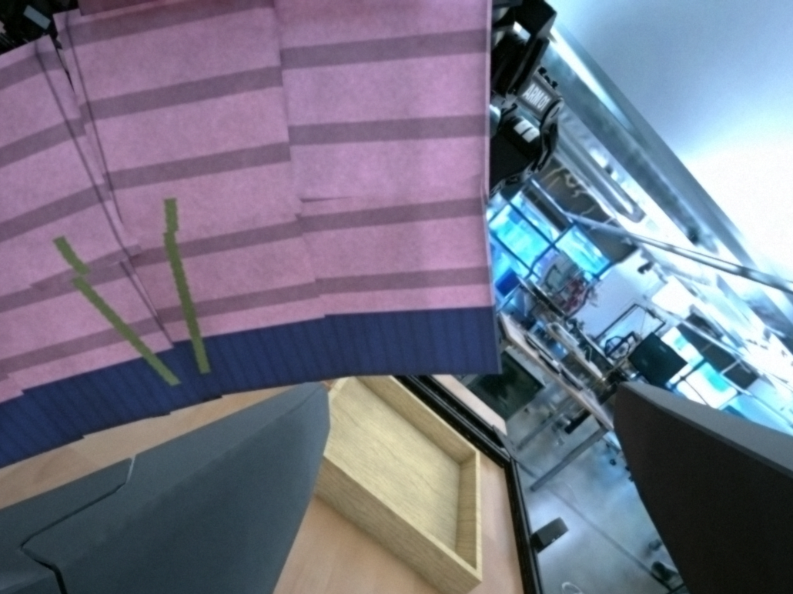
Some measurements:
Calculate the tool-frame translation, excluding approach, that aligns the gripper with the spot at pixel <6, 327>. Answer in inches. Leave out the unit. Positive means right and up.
-7.6, -0.5
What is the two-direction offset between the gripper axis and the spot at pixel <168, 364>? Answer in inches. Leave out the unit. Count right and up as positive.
-5.3, -1.3
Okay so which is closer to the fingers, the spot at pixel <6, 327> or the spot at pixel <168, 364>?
spot at pixel <168, 364>
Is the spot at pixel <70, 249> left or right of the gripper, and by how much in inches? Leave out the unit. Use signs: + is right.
-6.2
